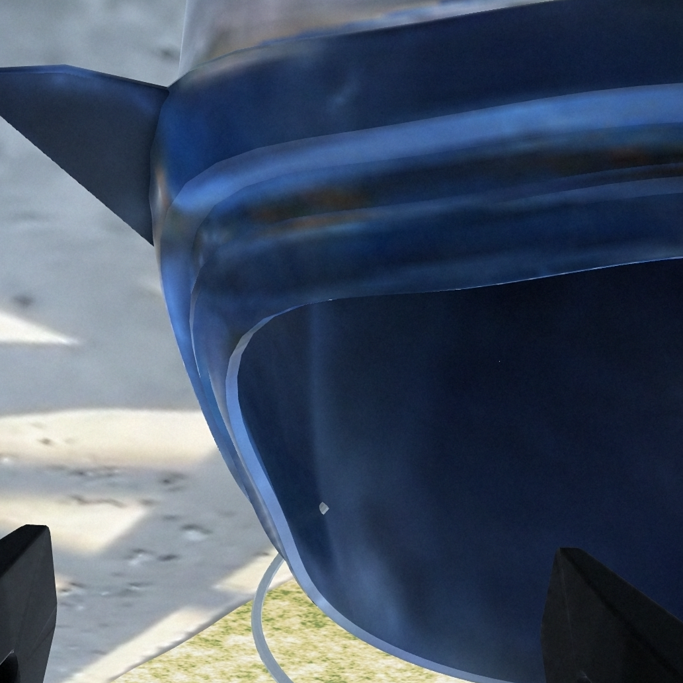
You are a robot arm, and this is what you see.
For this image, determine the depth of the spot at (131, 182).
Approximately 16.6 centimeters.
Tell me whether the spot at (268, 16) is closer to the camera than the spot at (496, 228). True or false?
False.
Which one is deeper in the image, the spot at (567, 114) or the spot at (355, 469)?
The spot at (355, 469).
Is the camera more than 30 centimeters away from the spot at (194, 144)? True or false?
False.
